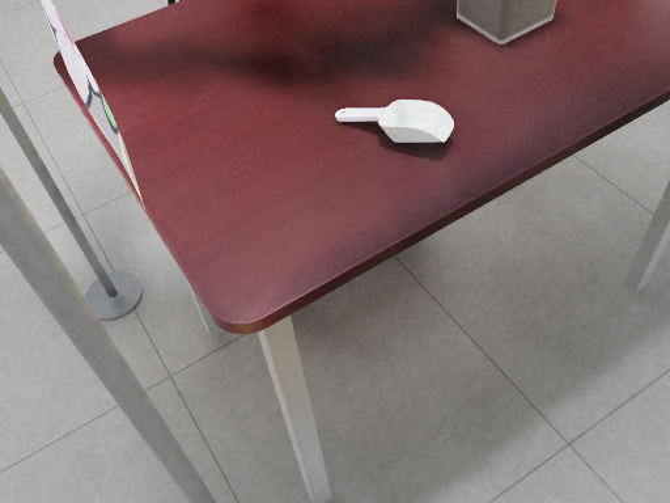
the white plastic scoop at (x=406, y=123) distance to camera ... 811 mm
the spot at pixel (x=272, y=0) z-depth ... 1021 mm
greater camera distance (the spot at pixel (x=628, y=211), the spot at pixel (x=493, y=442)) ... The spot at pixel (x=628, y=211)
